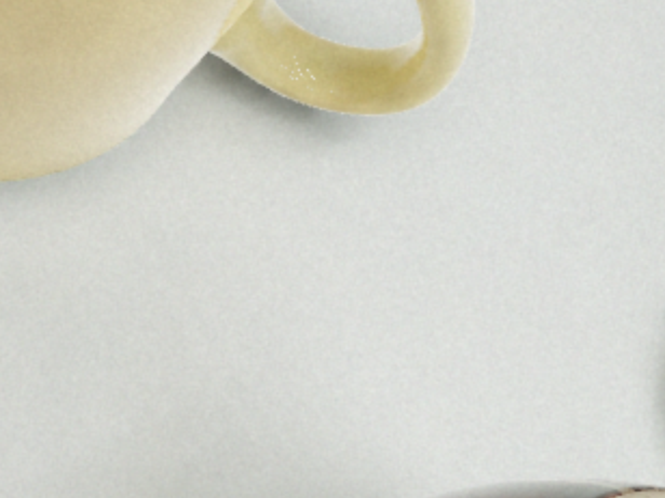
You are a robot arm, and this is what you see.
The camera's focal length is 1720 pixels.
[INFO] measured depth of the surface at [631, 475]: 12.5 in
[INFO] larger camera distance the surface at [266, 29] or the surface at [59, 76]: the surface at [266, 29]
[INFO] larger camera distance the surface at [296, 255] or the surface at [104, 102]: the surface at [296, 255]
[INFO] depth at the surface at [219, 466]: 11.3 in
[INFO] the surface at [37, 20] depth value: 9.2 in
